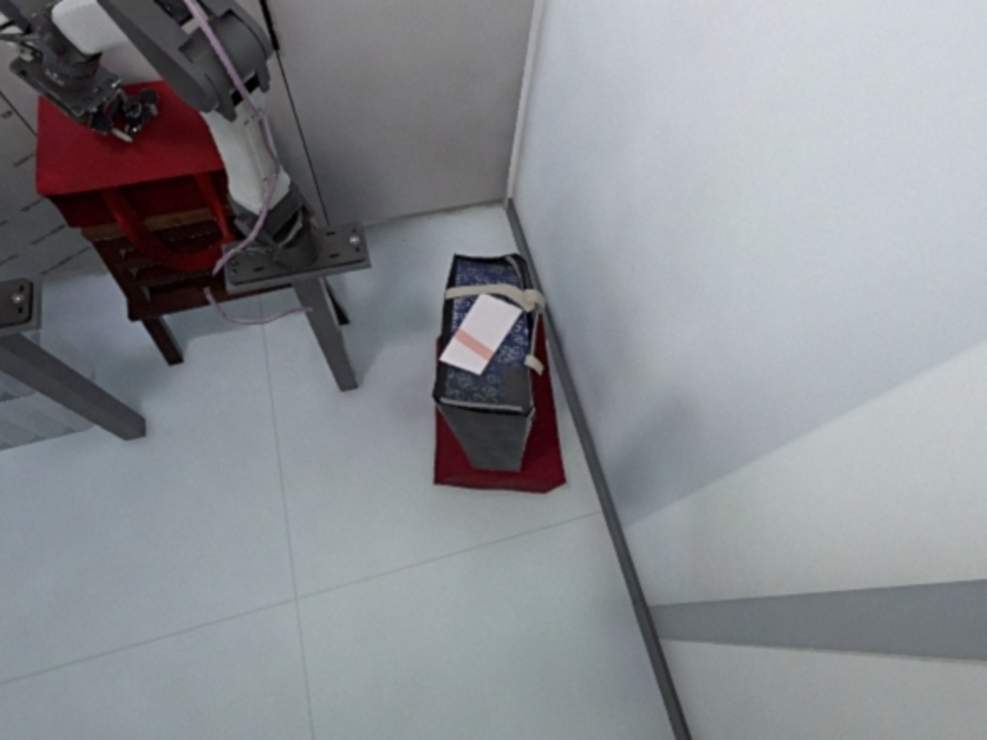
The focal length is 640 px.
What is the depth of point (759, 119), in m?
0.632
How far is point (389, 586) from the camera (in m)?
1.310
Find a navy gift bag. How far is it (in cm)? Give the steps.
Position in the image: (496, 379)
Opposite edges: (441, 353), (542, 366)
Apparent size = sqrt((542 - 441)**2 + (366 - 353)**2) = 102 px
True size ~ 17.8 cm
Distance from the camera = focal length * true size / apparent size = 640 * 17.8 / 102 = 111.7 cm
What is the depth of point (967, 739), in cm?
52.9
